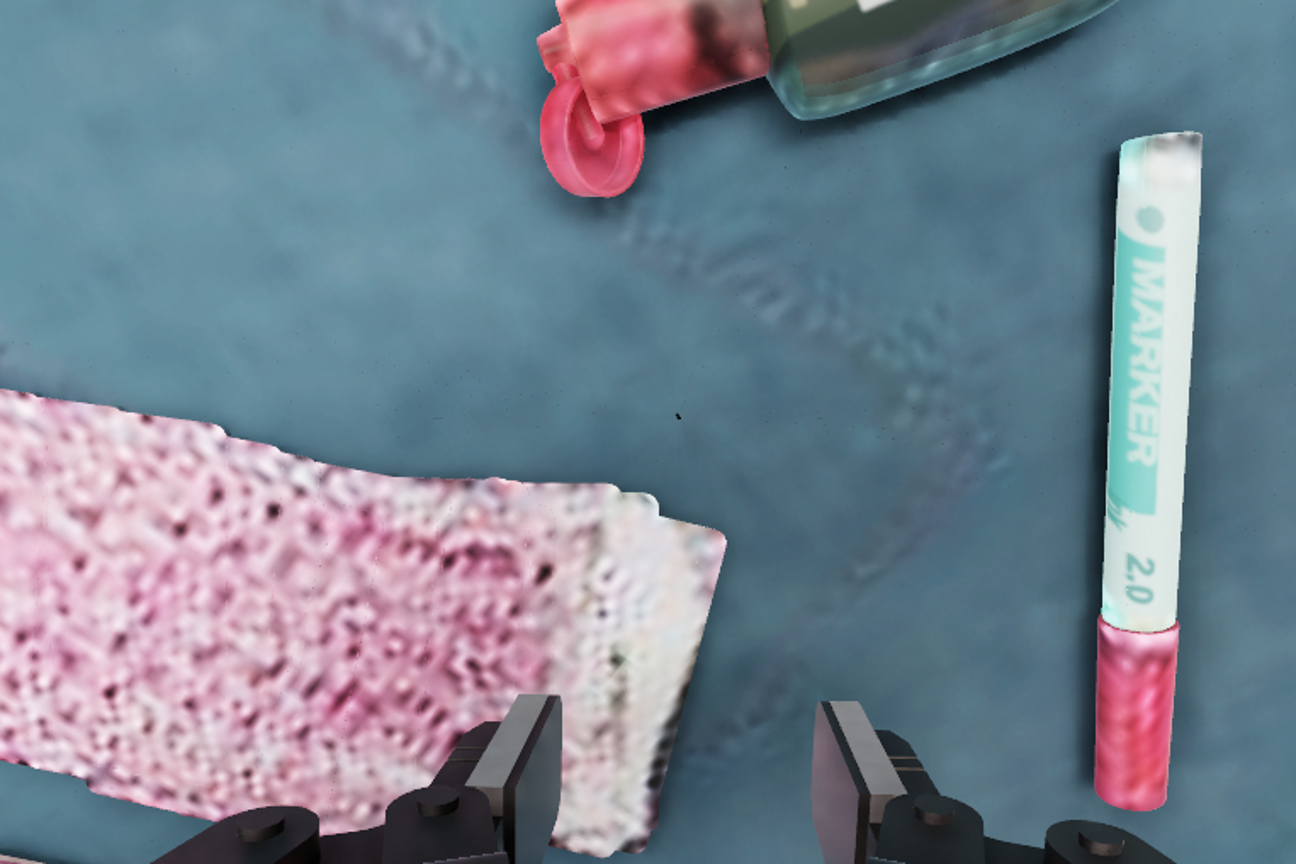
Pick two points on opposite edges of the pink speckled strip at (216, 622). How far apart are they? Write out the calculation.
Physical size: about 6.5 cm
Edges: (73, 602), (360, 643)
Apparent size = sqrt((360 - 73)^2 + (643 - 602)^2) = 290 px
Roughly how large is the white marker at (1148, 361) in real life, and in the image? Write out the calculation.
Physical size: about 10.2 cm
Edges: (1133, 631), (1162, 134)
Apparent size = sqrt((1162 - 1133)^2 + (631 - 134)^2) = 498 px
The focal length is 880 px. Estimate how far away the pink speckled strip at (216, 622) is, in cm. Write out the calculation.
Distance = focal length * physical size / apparent size = 880 * 6.5 / 290 = 19.7 cm
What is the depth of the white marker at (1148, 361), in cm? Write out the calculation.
Distance = focal length * physical size / apparent size = 880 * 10.2 / 498 = 18.0 cm
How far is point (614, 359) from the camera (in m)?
0.193
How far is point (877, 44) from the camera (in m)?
0.152
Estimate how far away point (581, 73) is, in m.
0.153
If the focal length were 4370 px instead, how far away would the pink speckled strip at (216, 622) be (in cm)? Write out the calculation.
Distance = focal length * physical size / apparent size = 4370 * 6.5 / 290 = 97.9 cm
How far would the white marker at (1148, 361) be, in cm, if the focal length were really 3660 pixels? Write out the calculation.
Distance = focal length * physical size / apparent size = 3660 * 10.2 / 498 = 75.0 cm
